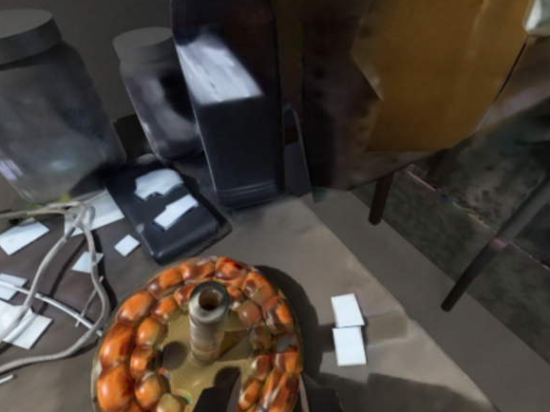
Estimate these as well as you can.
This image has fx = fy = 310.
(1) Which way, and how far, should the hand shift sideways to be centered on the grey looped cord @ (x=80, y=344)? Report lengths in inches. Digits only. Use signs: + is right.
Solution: -5.5
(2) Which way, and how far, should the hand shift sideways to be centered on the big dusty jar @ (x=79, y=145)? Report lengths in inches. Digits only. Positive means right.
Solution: -7.6
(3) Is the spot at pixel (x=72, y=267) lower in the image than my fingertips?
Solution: no
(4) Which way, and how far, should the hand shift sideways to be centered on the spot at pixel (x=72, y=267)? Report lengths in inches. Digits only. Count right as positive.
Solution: -7.2
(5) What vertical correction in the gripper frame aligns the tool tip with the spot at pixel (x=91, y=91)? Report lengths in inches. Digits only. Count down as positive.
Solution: -8.6
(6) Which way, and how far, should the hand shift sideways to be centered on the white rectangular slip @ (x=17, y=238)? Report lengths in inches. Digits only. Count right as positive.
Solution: -10.2
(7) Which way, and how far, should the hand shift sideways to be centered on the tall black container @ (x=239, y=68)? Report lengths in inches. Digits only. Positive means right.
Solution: -0.9
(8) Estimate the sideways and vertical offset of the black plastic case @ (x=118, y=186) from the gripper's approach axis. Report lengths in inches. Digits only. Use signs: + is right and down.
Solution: (-6.6, -5.0)
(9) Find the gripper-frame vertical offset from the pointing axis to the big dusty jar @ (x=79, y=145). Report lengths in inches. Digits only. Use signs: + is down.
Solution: -6.4
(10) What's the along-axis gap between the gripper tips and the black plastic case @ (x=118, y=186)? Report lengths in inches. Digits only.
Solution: 6.0
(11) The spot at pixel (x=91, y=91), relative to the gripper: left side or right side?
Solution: left
